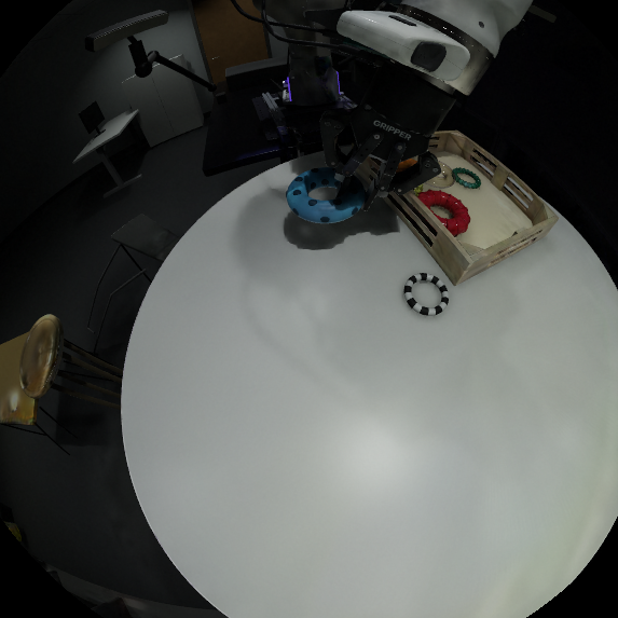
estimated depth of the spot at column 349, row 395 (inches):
10.6
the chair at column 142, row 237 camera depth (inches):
39.1
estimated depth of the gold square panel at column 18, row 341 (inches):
35.2
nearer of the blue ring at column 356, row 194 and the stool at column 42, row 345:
blue ring
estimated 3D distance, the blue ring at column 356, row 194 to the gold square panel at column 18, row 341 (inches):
76.6
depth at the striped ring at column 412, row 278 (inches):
12.5
